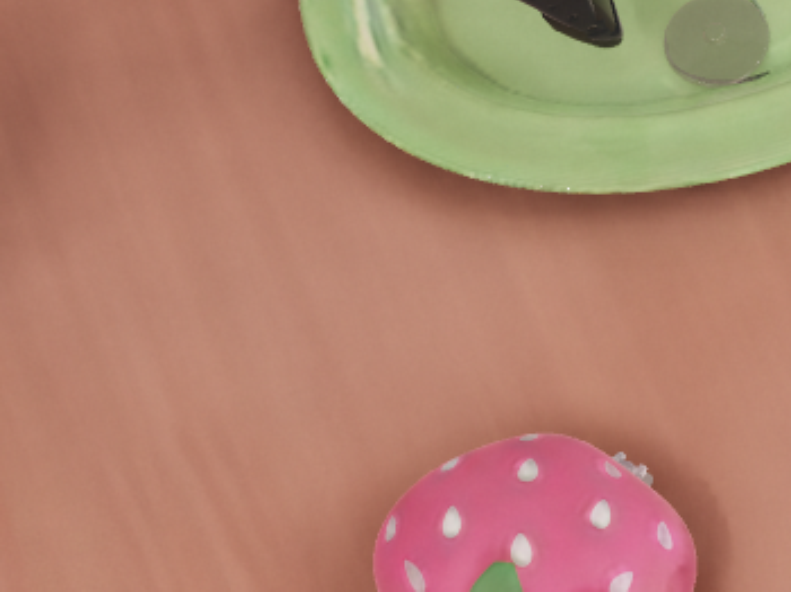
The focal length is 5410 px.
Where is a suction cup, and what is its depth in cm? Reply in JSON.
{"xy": [728, 39], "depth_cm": 139.4}
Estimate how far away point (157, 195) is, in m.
1.40
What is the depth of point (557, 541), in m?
1.29
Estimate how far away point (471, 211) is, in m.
1.39
